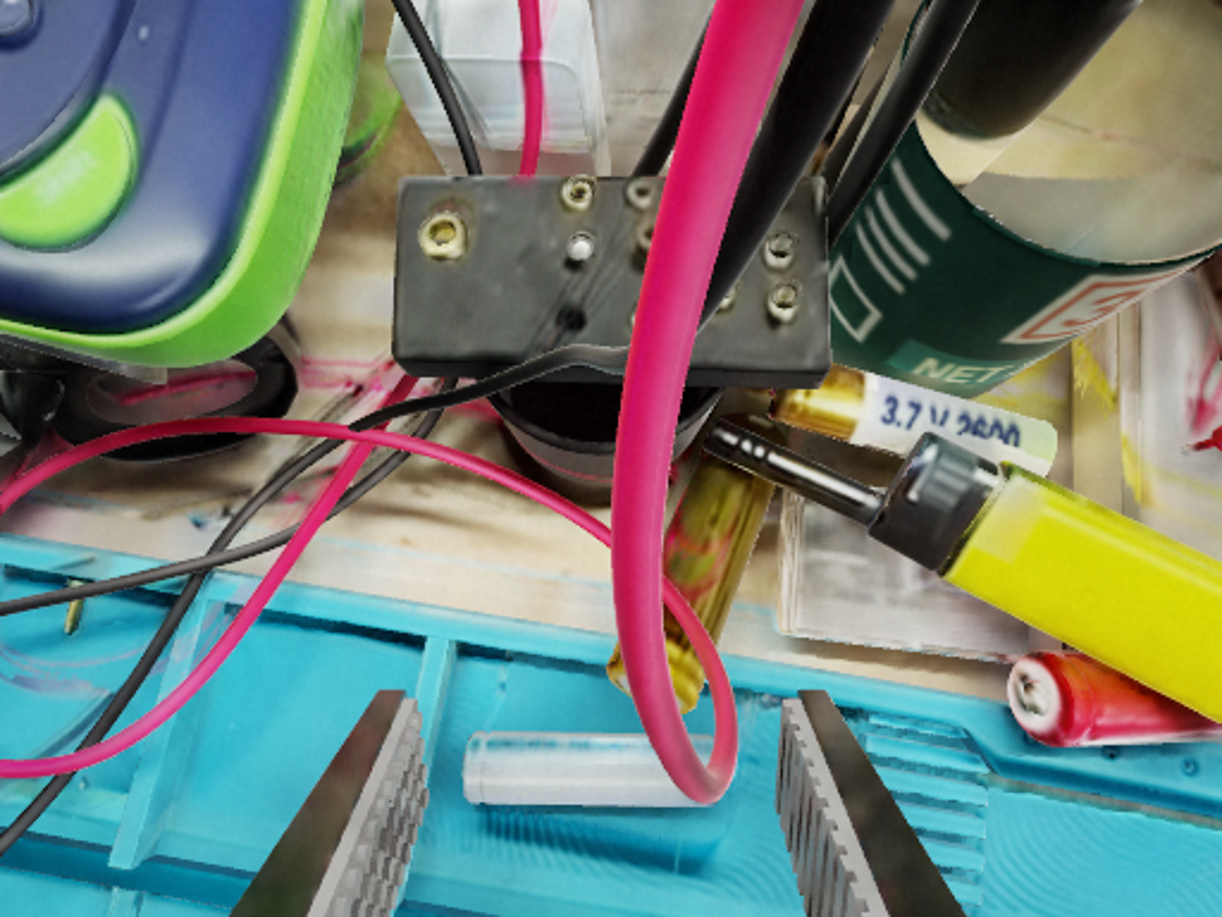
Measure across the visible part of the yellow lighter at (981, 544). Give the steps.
Real size ≈ 2.4 cm
Edge pixels: (959, 587), (1021, 468)
Size in pixels = sqrt((1021 - 959)^2 + (587 - 468)^2) = 134 px
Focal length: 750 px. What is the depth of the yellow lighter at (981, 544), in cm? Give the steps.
Distance from the camera = focal length * real size / size in pixels = 750 * 2.4 / 134 = 13.4 cm
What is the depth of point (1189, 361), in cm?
14.2
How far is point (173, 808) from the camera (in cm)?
15.5
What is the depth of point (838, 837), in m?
0.097
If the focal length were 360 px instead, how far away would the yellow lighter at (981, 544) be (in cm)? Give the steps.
Distance from the camera = focal length * real size / size in pixels = 360 * 2.4 / 134 = 6.4 cm
